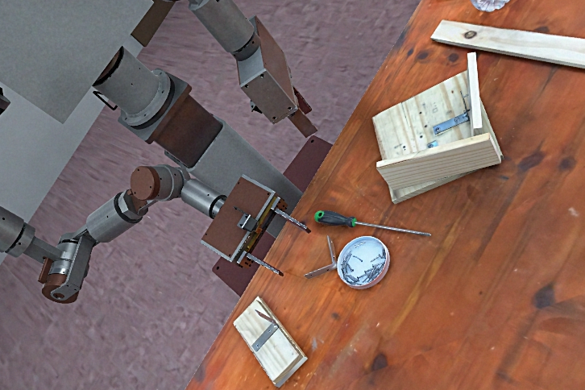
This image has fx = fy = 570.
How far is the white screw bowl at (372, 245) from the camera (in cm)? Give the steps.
Actual size ≈ 9.6 cm
Opposite edges: (344, 281), (383, 243)
Apparent size = √((383 − 344)² + (281 − 243)²) = 54 px
Depth = focal length × actual size / apparent size = 570 × 9.6 / 54 = 101.3 cm
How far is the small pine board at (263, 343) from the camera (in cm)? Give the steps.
Actual size ≈ 6.7 cm
Opposite edges: (253, 352), (282, 329)
Apparent size = √((282 − 253)² + (352 − 329)²) = 37 px
Depth = focal length × actual size / apparent size = 570 × 6.7 / 37 = 103.2 cm
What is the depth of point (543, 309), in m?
0.817
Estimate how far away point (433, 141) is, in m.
1.022
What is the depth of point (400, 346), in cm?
91.3
